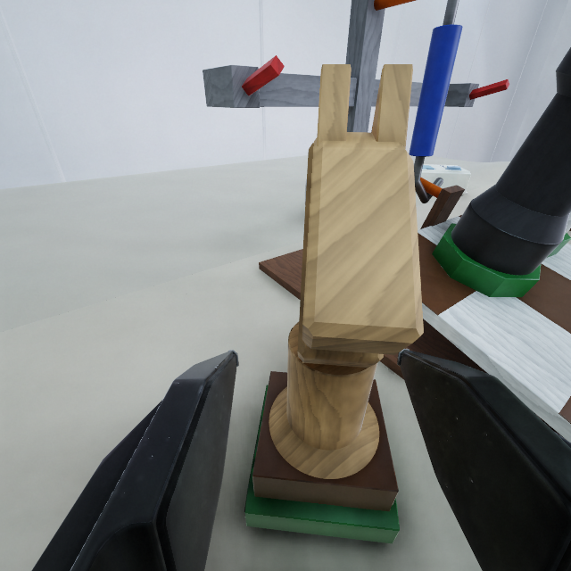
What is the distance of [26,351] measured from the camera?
0.156 meters

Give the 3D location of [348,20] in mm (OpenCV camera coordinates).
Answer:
(142, -597, 665)

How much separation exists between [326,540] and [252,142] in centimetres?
69.6

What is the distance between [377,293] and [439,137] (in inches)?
50.30

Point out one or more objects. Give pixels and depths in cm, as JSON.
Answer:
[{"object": "hook", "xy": [438, 91], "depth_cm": 14.8}, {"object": "knight", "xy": [306, 440], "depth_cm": 8.5}]

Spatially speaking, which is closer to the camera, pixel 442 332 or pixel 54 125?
pixel 442 332

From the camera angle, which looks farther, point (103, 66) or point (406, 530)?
point (103, 66)

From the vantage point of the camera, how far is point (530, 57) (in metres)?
1.195

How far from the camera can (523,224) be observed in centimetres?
12.1

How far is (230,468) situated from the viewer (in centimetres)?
10.8

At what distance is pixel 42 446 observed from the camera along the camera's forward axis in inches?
4.50

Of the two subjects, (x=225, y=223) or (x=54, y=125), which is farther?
(x=54, y=125)

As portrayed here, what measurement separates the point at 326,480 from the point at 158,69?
25.04 inches

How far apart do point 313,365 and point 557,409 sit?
0.304 ft

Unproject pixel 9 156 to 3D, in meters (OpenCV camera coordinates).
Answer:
(-0.413, -0.193, 0.440)

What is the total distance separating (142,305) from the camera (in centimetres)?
19.2

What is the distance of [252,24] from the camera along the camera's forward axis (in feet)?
1.821

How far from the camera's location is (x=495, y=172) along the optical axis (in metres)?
0.536
